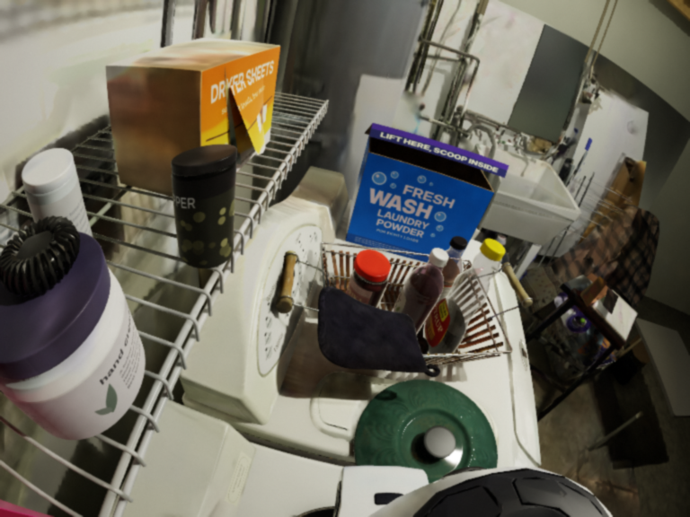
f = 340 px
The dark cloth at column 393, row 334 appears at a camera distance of 50.4 cm.
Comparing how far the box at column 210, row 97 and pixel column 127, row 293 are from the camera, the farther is pixel column 127, row 293.
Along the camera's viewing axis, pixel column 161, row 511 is 27.3 cm out.
